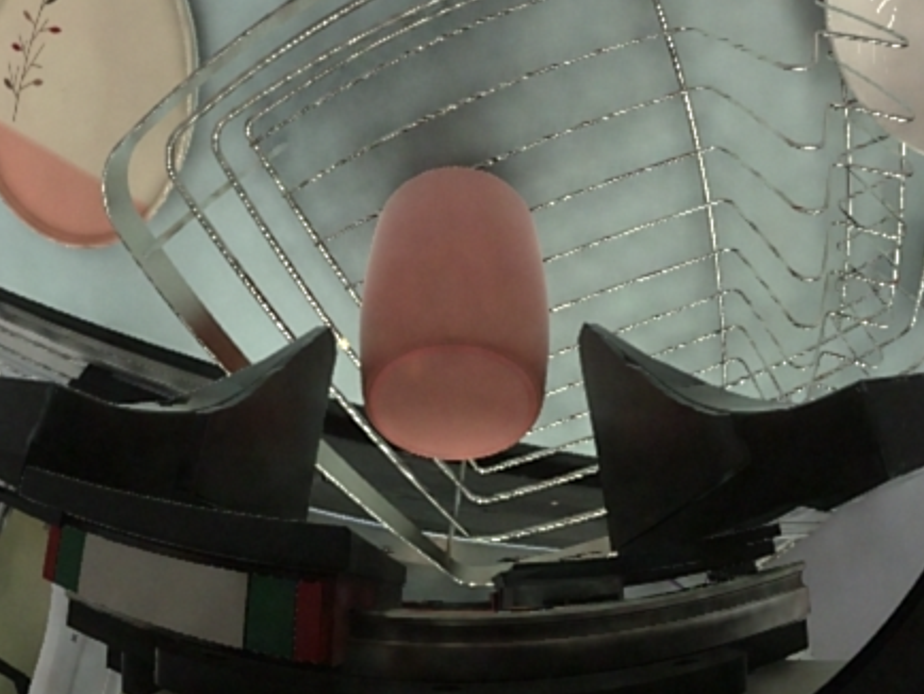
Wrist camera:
Euclidean distance, fingertips → the point at column 18, row 305?
[A] 75.9 cm
[B] 44.0 cm
[B] 44.0 cm
How far should I advance the hand so its fingertips are level with the point at column 33, row 175?
[A] 37.8 cm
[B] 20.5 cm
[C] 11.1 cm
[C] 11.1 cm
How far is the point at column 33, row 175 displaced sideways from the gripper fingers?
[A] 28.4 cm left
[B] 28.4 cm right
[A] 28.4 cm left
